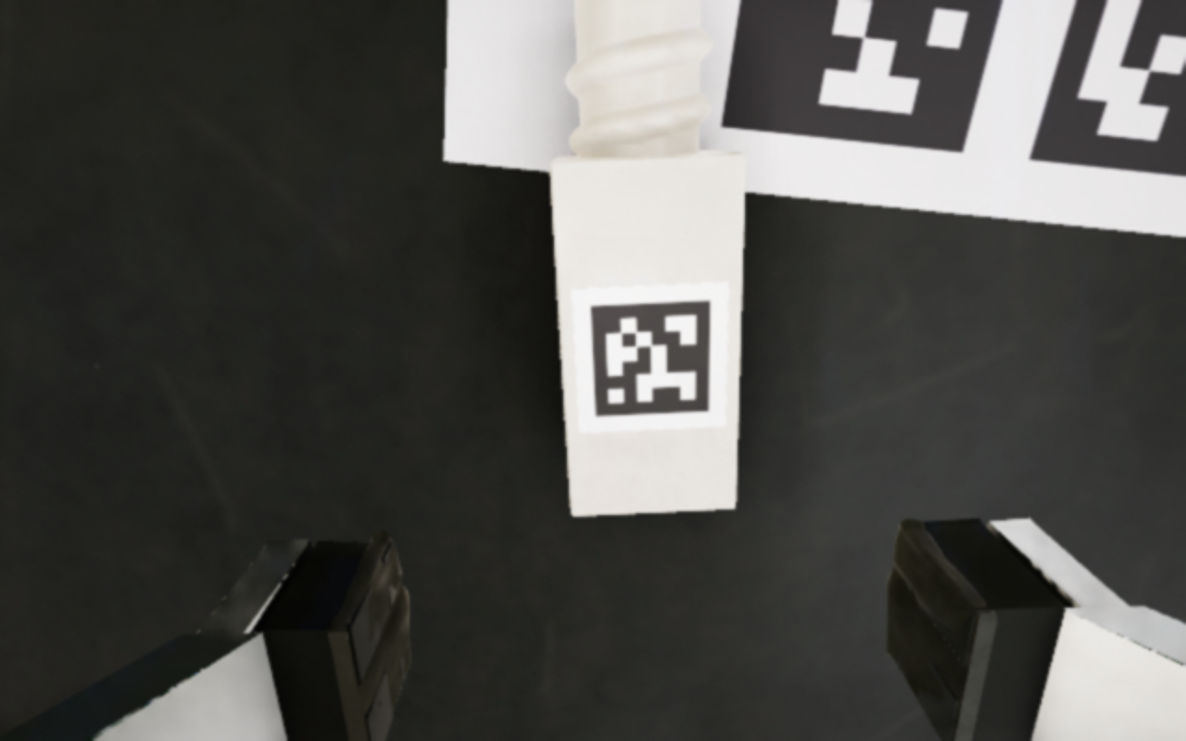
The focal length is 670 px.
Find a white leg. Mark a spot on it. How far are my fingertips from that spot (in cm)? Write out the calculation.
Where the fingertips would meet: pixel (647, 579), depth ≈ 8.3 cm
White leg: pixel (643, 436), depth ≈ 11.7 cm
Ahead = object depth - fingertip depth = 11.7 - 8.3 = 3.4 cm
Right of the fingertips ≈ 0.2 cm
Down from the fingertips ≈ -1.4 cm
Straight-line distance = √(ahead² + right² + down²) = √(3.4² + 0.2² + (-1.4)²) = 3.7 cm
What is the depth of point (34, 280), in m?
0.136
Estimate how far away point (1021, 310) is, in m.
0.142
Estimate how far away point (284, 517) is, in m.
0.155
